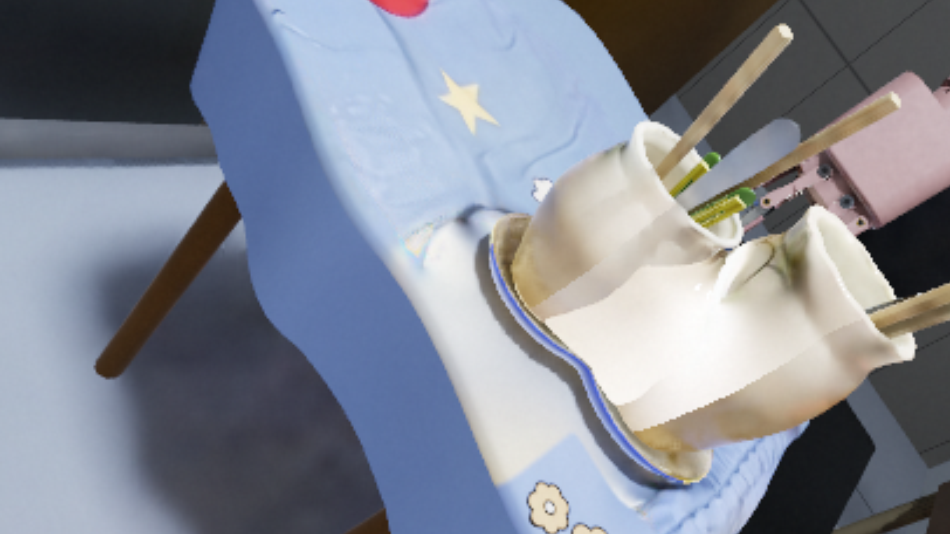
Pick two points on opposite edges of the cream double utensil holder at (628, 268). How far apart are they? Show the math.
True size ≈ 17.3 cm
Edges: (591, 154), (814, 417)
Size in pixels = √((814 - 591)² + (417 - 154)²) = 345 px
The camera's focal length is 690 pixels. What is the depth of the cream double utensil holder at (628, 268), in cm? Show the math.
Distance from the camera = focal length · true size / size in pixels = 690 · 17.3 / 345 = 34.6 cm
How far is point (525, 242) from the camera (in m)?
0.38
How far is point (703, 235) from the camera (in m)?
0.33
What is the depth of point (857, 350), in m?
0.32
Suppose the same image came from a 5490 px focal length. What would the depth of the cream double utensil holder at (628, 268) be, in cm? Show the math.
Distance from the camera = focal length · true size / size in pixels = 5490 · 17.3 / 345 = 275.3 cm
